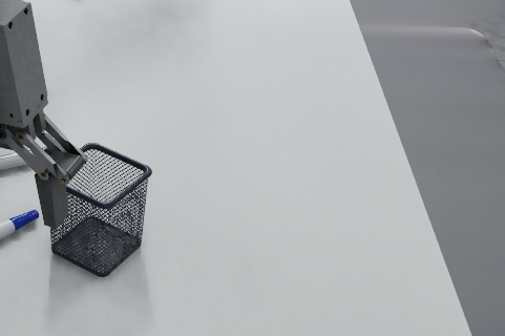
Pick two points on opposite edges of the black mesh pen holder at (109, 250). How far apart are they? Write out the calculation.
True size ≈ 11.8 cm
Edges: (83, 268), (125, 155)
Size in pixels = √((125 − 83)² + (268 − 155)²) = 121 px
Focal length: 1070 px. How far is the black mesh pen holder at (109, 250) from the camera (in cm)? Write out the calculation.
Depth = focal length × true size ÷ size in pixels = 1070 × 11.8 ÷ 121 = 104.3 cm
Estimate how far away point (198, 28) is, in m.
1.445
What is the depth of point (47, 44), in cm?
139.7
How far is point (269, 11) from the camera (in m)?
1.492
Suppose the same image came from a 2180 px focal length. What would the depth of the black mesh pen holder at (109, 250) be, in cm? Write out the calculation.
Depth = focal length × true size ÷ size in pixels = 2180 × 11.8 ÷ 121 = 212.6 cm
